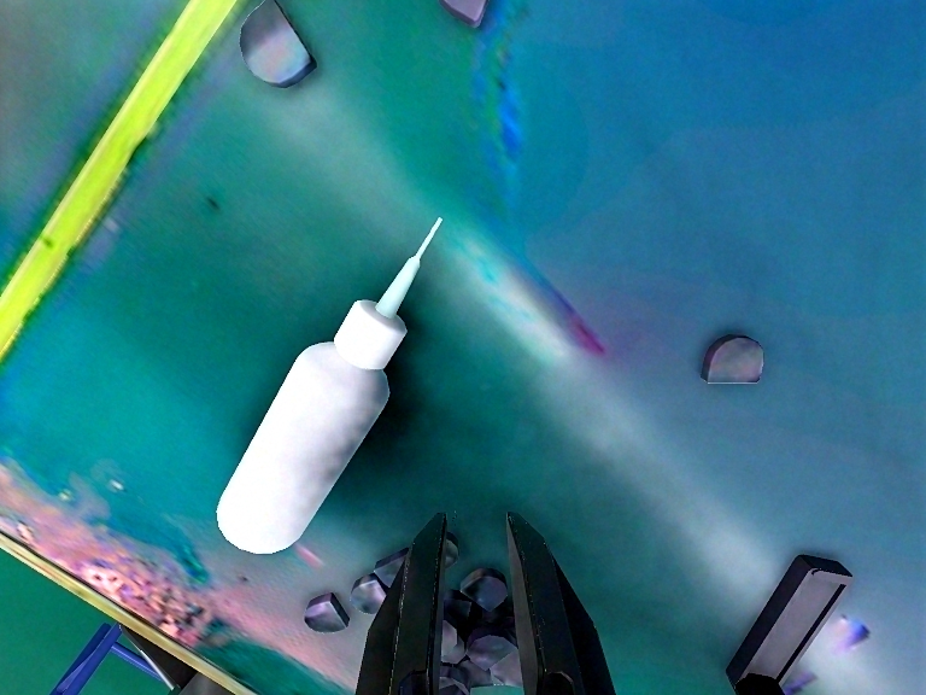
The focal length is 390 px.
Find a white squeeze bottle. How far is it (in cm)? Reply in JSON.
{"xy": [349, 374], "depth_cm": 11.9}
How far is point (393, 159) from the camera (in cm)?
12.5
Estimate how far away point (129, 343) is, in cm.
14.7
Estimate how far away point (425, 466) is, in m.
0.160
